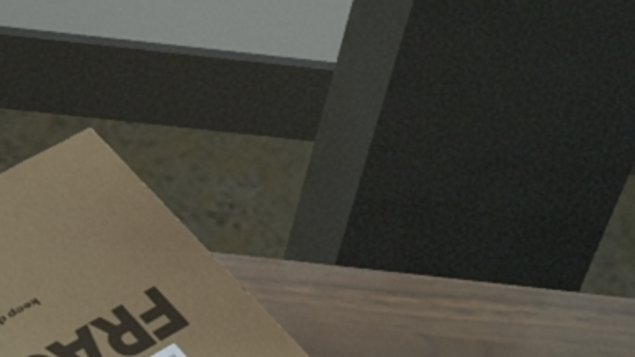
- Now determine: the spot at x=139, y=43 or the spot at x=174, y=323, which is farther from the camera?
- the spot at x=139, y=43
- 300 cm — is the spot at x=71, y=36 closer than that to the camera?
- yes
- Compare the depth of the spot at x=527, y=85 and the spot at x=77, y=269. Which is farther?
- the spot at x=527, y=85
